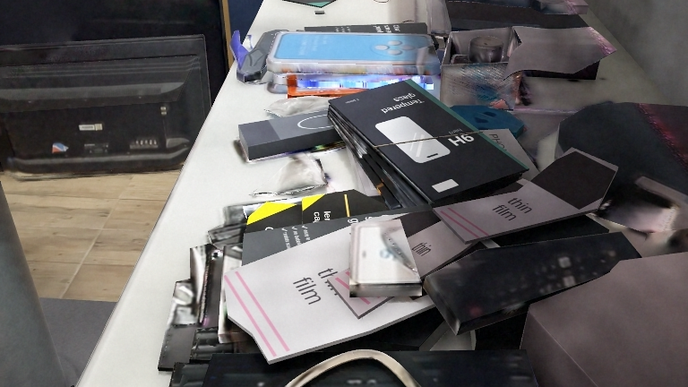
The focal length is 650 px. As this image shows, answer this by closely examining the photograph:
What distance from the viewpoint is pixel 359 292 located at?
0.408 meters

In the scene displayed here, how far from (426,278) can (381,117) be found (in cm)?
24.9

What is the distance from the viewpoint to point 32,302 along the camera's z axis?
94.6 centimetres

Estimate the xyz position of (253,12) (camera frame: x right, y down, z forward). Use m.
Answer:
(-0.274, -0.543, 1.950)

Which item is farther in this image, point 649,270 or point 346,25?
point 346,25

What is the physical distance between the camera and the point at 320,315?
1.312 feet

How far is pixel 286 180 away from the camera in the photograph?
58.6cm

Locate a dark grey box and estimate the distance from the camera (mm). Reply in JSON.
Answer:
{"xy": [275, 136], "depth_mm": 633}

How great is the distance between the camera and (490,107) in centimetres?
70.7

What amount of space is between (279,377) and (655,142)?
0.438m

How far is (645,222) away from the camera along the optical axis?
0.502 m

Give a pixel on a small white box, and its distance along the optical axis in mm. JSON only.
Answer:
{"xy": [383, 241], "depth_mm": 442}

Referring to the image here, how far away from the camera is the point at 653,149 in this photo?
60.4 cm

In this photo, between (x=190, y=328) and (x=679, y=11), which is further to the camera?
(x=679, y=11)

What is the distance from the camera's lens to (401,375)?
1.210 feet

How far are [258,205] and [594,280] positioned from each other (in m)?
0.273

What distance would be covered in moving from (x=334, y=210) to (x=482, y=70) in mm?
272

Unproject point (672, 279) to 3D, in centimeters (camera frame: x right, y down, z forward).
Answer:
(20.9, 5.5, 41.3)
